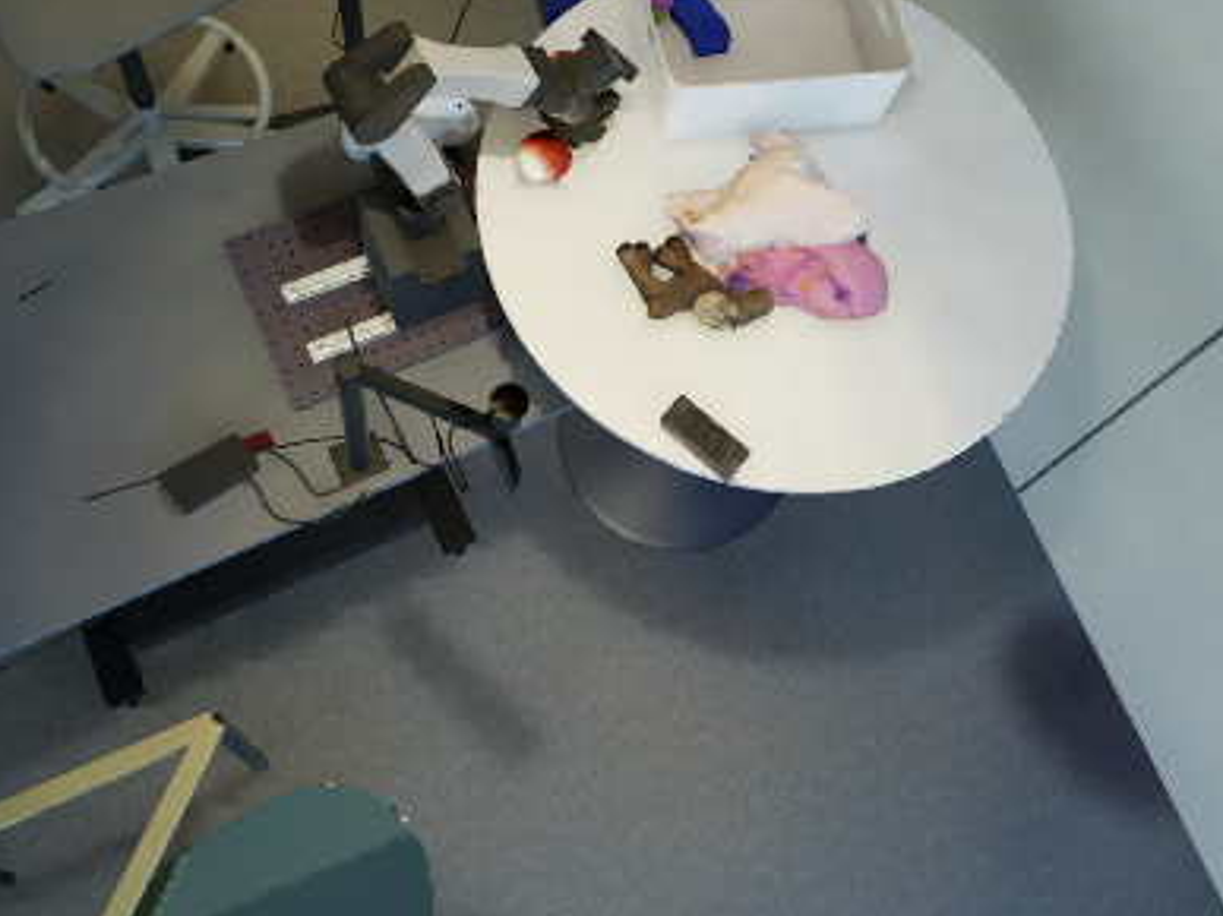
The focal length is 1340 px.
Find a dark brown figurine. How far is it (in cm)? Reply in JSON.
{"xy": [699, 298], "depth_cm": 186.9}
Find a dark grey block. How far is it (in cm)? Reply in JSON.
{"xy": [718, 450], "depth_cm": 181.8}
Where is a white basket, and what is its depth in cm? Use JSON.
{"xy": [797, 39], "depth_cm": 217.8}
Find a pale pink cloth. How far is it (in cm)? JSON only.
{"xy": [797, 206], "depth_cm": 191.4}
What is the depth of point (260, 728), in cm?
260.6
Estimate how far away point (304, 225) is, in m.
2.105
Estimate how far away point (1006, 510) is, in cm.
306.4
